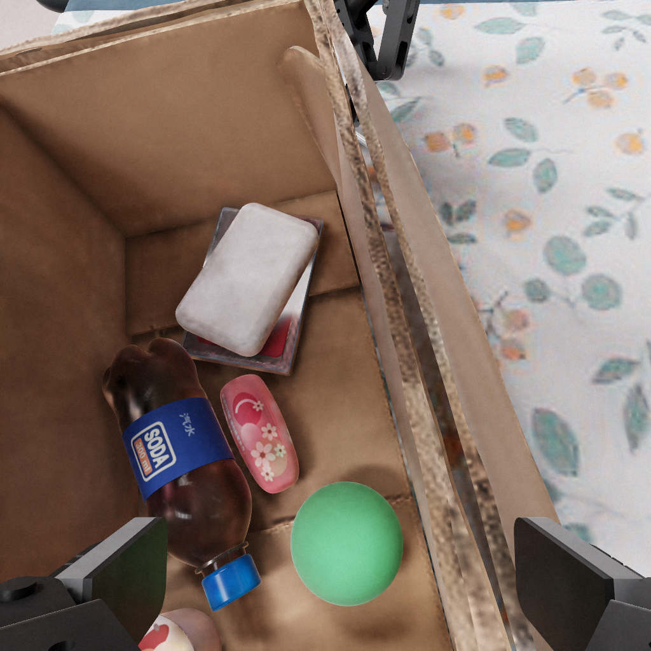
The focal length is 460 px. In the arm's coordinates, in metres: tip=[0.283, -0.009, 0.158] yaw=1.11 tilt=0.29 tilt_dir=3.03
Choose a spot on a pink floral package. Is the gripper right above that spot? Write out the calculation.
Pink floral package: at (281, 464)
Going straight down, the gripper lands at: (357, 529)
Offset right in the picture ≈ -0.046 m
Offset up in the picture ≈ 0.035 m
Picture right, in the arm's axes = (cos(yaw), sin(yaw)) = (cos(1.11), sin(1.11)) = (0.445, 0.896)
Picture up, in the arm's axes = (-sin(yaw), cos(yaw)) = (-0.896, 0.445)
Move = offset right · picture right + offset up · picture up = -0.046 · (0.445, 0.896) + 0.035 · (-0.896, 0.445) = (-0.052, -0.026) m
Goal = tip + move = (0.283, -0.009) + (-0.052, -0.026) = (0.231, -0.035) m
Distance to move = √((-0.052)² + (-0.026)²) = 0.058 m
Lined up (within 0.02 m)? 0.058 ≥ 0.02, so no
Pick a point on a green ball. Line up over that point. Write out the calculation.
Green ball: at (342, 517)
Going straight down, the gripper lands at: (357, 529)
Offset right in the picture ≈ -0.008 m
Offset up in the picture ≈ 0.006 m
Picture right, in the arm's axes = (cos(yaw), sin(yaw)) = (cos(1.11), sin(1.11)) = (0.445, 0.896)
Picture up, in the arm's axes = (-sin(yaw), cos(yaw)) = (-0.896, 0.445)
Move = offset right · picture right + offset up · picture up = -0.008 · (0.445, 0.896) + 0.006 · (-0.896, 0.445) = (-0.009, -0.004) m
Goal = tip + move = (0.283, -0.009) + (-0.009, -0.004) = (0.274, -0.013) m
Distance to move = √((-0.009)² + (-0.004)²) = 0.010 m
Lined up before moving (within 0.02 m)? 0.010 < 0.02, so yes
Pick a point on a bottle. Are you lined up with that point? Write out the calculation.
Bottle: at (184, 461)
Going straight down, the gripper lands at: (357, 529)
Offset right in the picture ≈ -0.097 m
Offset up in the picture ≈ 0.034 m
Picture right, in the arm's axes = (cos(yaw), sin(yaw)) = (cos(1.11), sin(1.11)) = (0.445, 0.896)
Picture up, in the arm's axes = (-sin(yaw), cos(yaw)) = (-0.896, 0.445)
Move = offset right · picture right + offset up · picture up = -0.097 · (0.445, 0.896) + 0.034 · (-0.896, 0.445) = (-0.074, -0.072) m
Goal = tip + move = (0.283, -0.009) + (-0.074, -0.072) = (0.209, -0.081) m
Distance to move = √((-0.074)² + (-0.072)²) = 0.103 m
Lined up (within 0.02 m)? 0.103 ≥ 0.02, so no
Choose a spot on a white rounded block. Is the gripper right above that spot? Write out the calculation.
White rounded block: at (254, 276)
Going straight down, the gripper lands at: (357, 529)
Offset right in the picture ≈ -0.069 m
Offset up in the picture ≈ 0.160 m
Picture right, in the arm's axes = (cos(yaw), sin(yaw)) = (cos(1.11), sin(1.11)) = (0.445, 0.896)
Picture up, in the arm's axes = (-sin(yaw), cos(yaw)) = (-0.896, 0.445)
Move = offset right · picture right + offset up · picture up = -0.069 · (0.445, 0.896) + 0.160 · (-0.896, 0.445) = (-0.174, 0.009) m
Goal = tip + move = (0.283, -0.009) + (-0.174, 0.009) = (0.109, 0.000) m
Distance to move = √((-0.174)² + 0.009²) = 0.174 m
Lined up (within 0.02 m)? 0.174 ≥ 0.02, so no
